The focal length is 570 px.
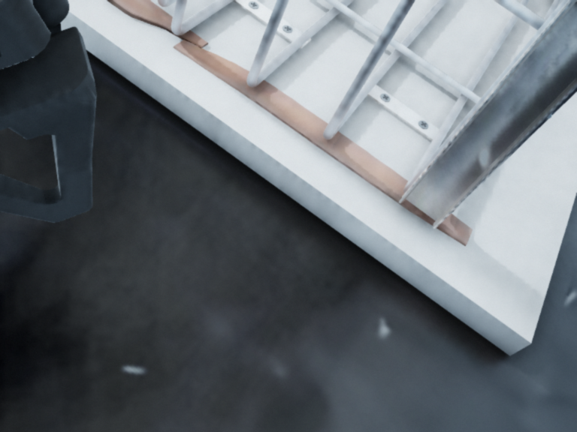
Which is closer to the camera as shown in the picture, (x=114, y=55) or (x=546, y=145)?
(x=114, y=55)

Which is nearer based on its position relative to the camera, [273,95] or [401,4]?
[401,4]

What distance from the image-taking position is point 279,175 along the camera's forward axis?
29.2 cm

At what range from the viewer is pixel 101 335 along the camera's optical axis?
0.227 meters

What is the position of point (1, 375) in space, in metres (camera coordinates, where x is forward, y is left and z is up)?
(0.207, 0.104, -0.058)

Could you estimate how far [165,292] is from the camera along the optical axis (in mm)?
247

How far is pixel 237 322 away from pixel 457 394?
109 millimetres

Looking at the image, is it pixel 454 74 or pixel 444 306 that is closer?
pixel 444 306

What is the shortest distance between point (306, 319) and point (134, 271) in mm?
79

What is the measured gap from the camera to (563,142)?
0.382 metres

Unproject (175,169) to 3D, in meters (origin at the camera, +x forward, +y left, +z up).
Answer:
(0.285, 0.056, 0.023)

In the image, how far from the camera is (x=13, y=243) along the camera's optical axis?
23.6cm

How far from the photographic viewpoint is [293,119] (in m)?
0.305

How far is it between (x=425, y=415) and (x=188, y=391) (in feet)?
0.348

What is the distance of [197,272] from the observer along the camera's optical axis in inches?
10.12

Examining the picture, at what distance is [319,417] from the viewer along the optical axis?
239 millimetres

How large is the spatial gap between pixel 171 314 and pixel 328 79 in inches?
6.71
